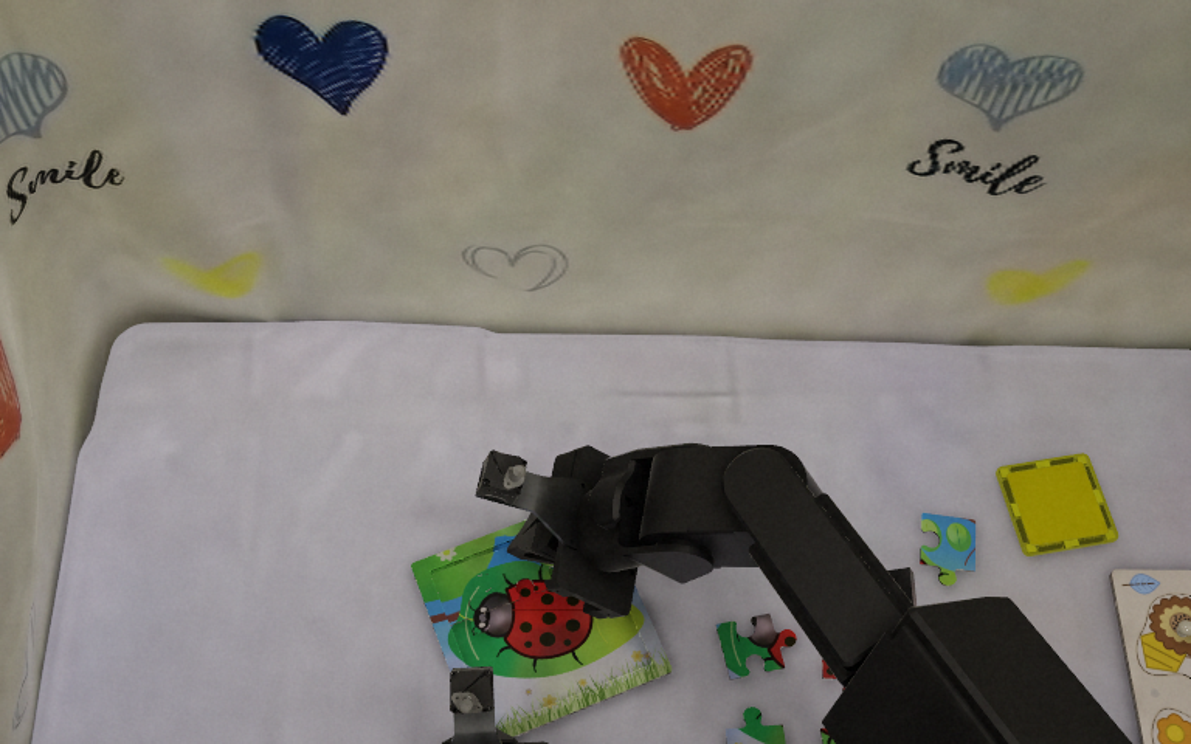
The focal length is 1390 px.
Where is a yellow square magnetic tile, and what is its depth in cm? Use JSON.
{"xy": [1036, 495], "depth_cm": 106.0}
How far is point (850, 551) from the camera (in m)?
0.765
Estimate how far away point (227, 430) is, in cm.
107.7
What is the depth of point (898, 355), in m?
1.121
